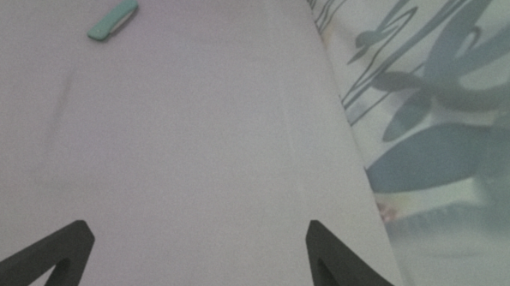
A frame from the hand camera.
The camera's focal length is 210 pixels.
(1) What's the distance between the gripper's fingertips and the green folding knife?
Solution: 13.7 in
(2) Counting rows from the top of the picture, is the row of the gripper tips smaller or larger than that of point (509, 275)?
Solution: Smaller
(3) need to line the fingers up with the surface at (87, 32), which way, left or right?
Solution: Left
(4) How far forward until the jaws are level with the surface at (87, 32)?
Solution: 10.9 in
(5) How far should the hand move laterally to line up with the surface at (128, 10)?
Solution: 5.7 in to the left
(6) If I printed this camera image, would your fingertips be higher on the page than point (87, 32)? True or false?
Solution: False
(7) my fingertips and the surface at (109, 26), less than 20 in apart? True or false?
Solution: True
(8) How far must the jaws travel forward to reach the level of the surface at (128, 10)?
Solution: 12.9 in
